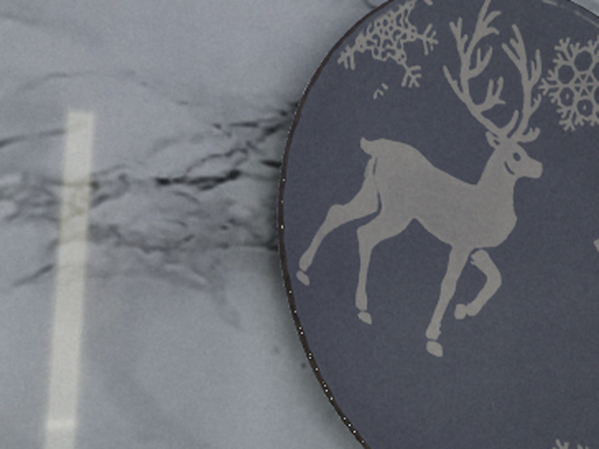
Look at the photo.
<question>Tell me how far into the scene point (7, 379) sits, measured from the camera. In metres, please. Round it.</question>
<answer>About 0.17m</answer>
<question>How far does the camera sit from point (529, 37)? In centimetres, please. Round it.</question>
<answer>About 23cm</answer>
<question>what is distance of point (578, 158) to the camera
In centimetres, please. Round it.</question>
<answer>About 24cm</answer>
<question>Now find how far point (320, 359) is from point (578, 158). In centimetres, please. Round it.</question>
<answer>About 15cm</answer>
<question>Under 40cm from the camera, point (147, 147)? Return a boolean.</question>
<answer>True</answer>
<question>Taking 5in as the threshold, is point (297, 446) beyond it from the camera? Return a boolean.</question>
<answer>True</answer>
